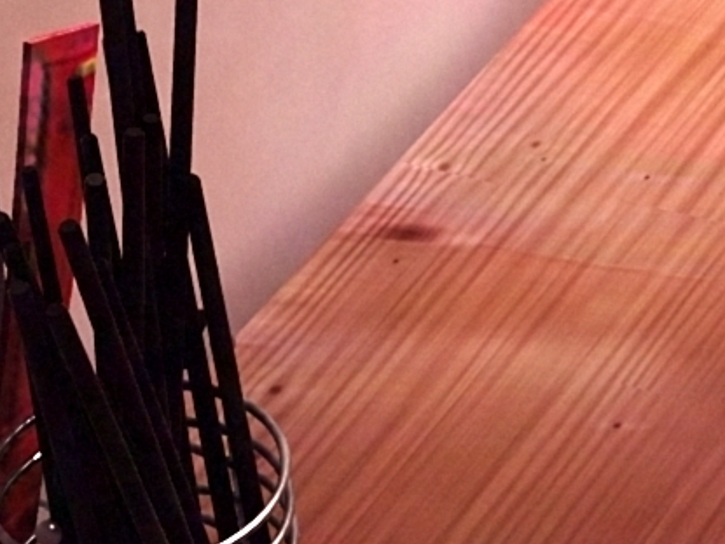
Q1. In this image, which is closer: the black chopsticks at 128,452 or pixel 500,84?
A1. black chopsticks at 128,452

Q2. I need the actual distance from pixel 490,210 to the black chopsticks at 128,452, not the on-screen one. In centimeters, please. Digits only.
A2. 42.6

Q3. What's the as-the-crow-flies distance from pixel 500,84 to pixel 414,410 in centimeters? Digits only.
A3. 20.0

Q4. Compute the depth of pixel 414,410 in camera coordinates. In centimeters, please. Digits only.
A4. 112.4

Q5. Compute the depth of pixel 168,62 in camera coordinates. In centimeters, please. Digits only.
A5. 113.0

Q6. Of the two, pixel 523,424 and pixel 95,396, which is closest to the camera?
A6. pixel 95,396

